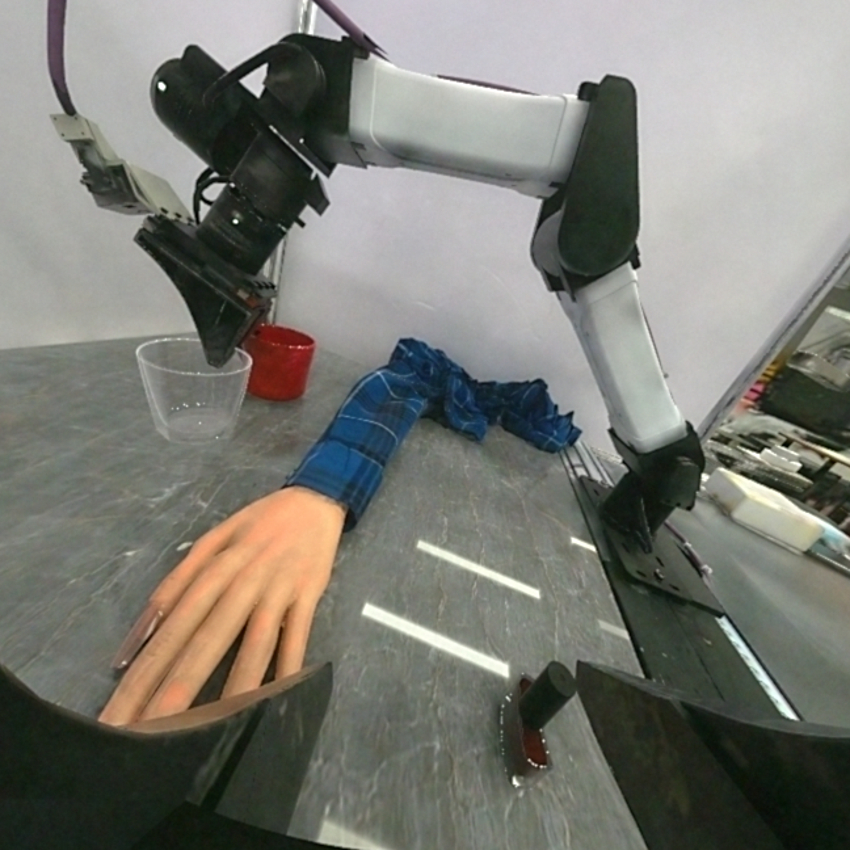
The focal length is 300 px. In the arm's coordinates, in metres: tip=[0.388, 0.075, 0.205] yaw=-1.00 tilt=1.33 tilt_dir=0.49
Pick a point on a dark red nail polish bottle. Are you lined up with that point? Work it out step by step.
Dark red nail polish bottle: pixel (516, 747)
Going straight down, the gripper lands at: (373, 787)
Offset right in the image ≈ 0.070 m
Offset up in the image ≈ 0.015 m
Image right, in the arm's axes = (cos(yaw), sin(yaw)) = (cos(-1.00), sin(-1.00)) = (0.540, -0.841)
Image up, in the arm's axes = (-sin(yaw), cos(yaw)) = (0.841, 0.540)
Move = offset right · image right + offset up · image up = 0.070 · (0.540, -0.841) + 0.015 · (0.841, 0.540) = (0.050, -0.051) m
Target = tip + move = (0.388, 0.075) + (0.050, -0.051) = (0.438, 0.024) m
Length of the move = √(0.050² + (-0.051)²) = 0.071 m
Lined up (within 0.02 m)? 0.071 ≥ 0.02, so no
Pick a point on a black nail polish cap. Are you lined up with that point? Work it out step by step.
Black nail polish cap: pixel (558, 693)
Going straight down, the gripper lands at: (373, 787)
Offset right in the image ≈ 0.074 m
Offset up in the image ≈ 0.020 m
Image right, in the arm's axes = (cos(yaw), sin(yaw)) = (cos(-1.00), sin(-1.00)) = (0.540, -0.841)
Image up, in the arm's axes = (-sin(yaw), cos(yaw)) = (0.841, 0.540)
Move = offset right · image right + offset up · image up = 0.074 · (0.540, -0.841) + 0.020 · (0.841, 0.540) = (0.057, -0.051) m
Target = tip + move = (0.388, 0.075) + (0.057, -0.051) = (0.445, 0.024) m
Length of the move = √(0.057² + (-0.051)²) = 0.076 m
Lined up (within 0.02 m)? 0.076 ≥ 0.02, so no
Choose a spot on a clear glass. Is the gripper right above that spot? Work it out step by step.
Clear glass: pixel (201, 417)
Going straight down, the gripper lands at: (373, 787)
Offset right in the image ≈ -0.207 m
Offset up in the image ≈ 0.191 m
Image right, in the arm's axes = (cos(yaw), sin(yaw)) = (cos(-1.00), sin(-1.00)) = (0.540, -0.841)
Image up, in the arm's axes = (-sin(yaw), cos(yaw)) = (0.841, 0.540)
Move = offset right · image right + offset up · image up = -0.207 · (0.540, -0.841) + 0.191 · (0.841, 0.540) = (0.049, 0.277) m
Target = tip + move = (0.388, 0.075) + (0.049, 0.277) = (0.437, 0.352) m
Length of the move = √(0.049² + 0.277²) = 0.281 m
Lined up (within 0.02 m)? 0.281 ≥ 0.02, so no
